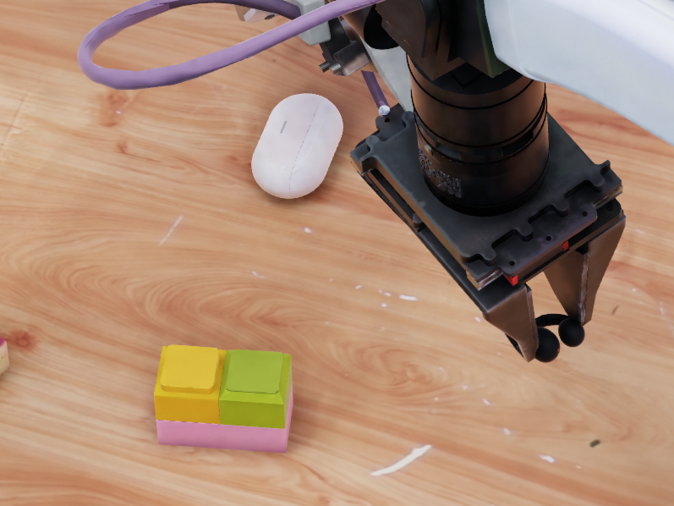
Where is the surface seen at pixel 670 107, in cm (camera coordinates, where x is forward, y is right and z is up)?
(129.9, 12.4, 5.4)

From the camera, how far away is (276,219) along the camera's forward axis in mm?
1832

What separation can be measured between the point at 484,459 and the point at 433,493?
0.110 feet

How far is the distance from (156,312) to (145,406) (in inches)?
2.45

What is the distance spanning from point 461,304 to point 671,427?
0.132m

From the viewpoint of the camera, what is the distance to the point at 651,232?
5.975ft

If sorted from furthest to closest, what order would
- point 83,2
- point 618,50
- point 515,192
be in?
1. point 83,2
2. point 515,192
3. point 618,50

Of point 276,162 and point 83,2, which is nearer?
point 276,162

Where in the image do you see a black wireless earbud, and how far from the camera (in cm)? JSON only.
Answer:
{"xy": [567, 330], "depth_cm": 160.0}

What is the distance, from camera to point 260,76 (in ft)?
6.244

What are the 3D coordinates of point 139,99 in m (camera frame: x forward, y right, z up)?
(1.893, -0.107, 0.083)

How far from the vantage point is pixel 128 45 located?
75.64 inches

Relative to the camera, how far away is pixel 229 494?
1.711 metres

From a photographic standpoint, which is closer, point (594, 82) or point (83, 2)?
point (594, 82)

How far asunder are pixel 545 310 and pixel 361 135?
0.157 meters

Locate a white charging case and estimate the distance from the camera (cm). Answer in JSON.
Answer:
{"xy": [277, 154], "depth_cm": 183.0}

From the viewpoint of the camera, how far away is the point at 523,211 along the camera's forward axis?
1525mm

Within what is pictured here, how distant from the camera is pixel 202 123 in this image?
1880 millimetres

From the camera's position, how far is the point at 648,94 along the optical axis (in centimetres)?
130.8
